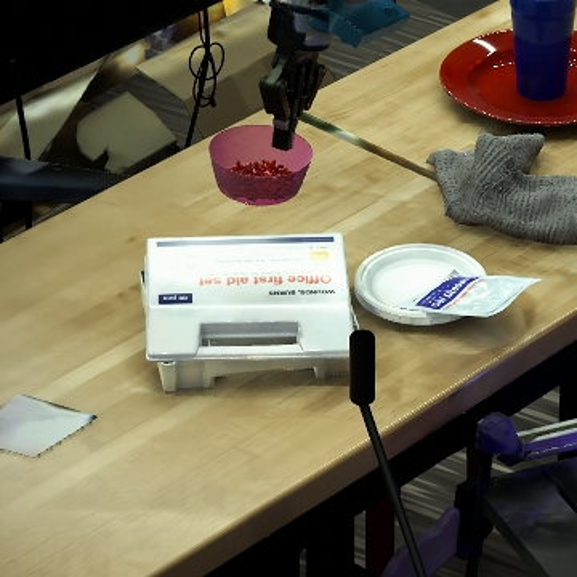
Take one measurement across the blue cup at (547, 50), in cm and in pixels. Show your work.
Real size: about 7.2 cm
Edges: (512, 50), (570, 50)
Apparent size = 570 - 512 = 58 px
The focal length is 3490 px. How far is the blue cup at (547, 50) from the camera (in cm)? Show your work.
Distance = focal length * real size / apparent size = 3490 * 7.2 / 58 = 433.2 cm
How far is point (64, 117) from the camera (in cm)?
590.5
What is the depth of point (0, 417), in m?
3.806
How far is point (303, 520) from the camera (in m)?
3.773
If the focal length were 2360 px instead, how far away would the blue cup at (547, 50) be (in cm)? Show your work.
Distance = focal length * real size / apparent size = 2360 * 7.2 / 58 = 293.0 cm
